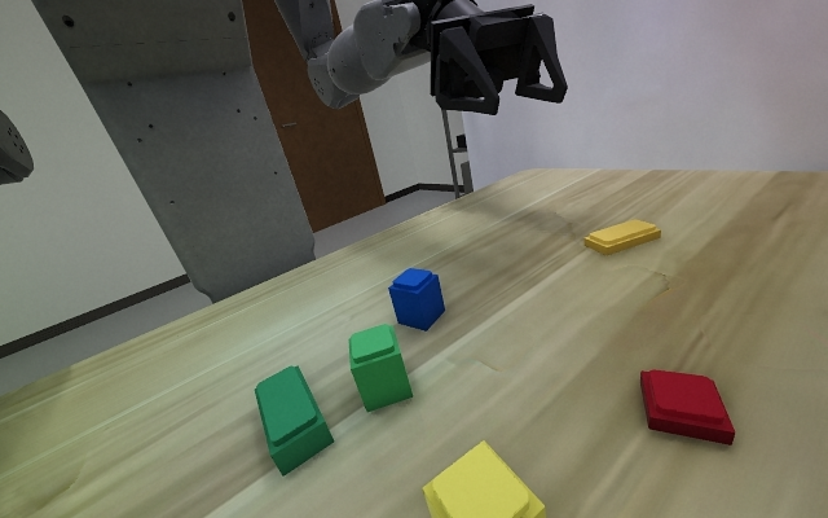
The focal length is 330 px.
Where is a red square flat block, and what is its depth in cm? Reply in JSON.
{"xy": [685, 415], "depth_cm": 15.6}
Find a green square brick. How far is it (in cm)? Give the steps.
Location: (374, 376)
Edge pixels: (366, 329), (389, 405)
Apparent span = √((389 − 366)² + (405 − 329)²) = 79 px
Physical span ≈ 5.1 cm
Distance from the camera = focal length × physical span / apparent span = 330 × 5.1 / 79 = 21.3 cm
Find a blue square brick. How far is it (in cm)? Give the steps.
Location: (414, 285)
Edge pixels: (410, 268), (423, 329)
Apparent span = √((423 − 410)² + (329 − 268)²) = 62 px
Physical span ≈ 5.4 cm
Distance from the camera = focal length × physical span / apparent span = 330 × 5.4 / 62 = 28.7 cm
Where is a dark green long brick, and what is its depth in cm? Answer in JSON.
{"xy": [287, 415], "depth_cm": 19.3}
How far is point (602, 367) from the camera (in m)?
0.206
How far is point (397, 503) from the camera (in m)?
0.159
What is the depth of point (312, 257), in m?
0.548
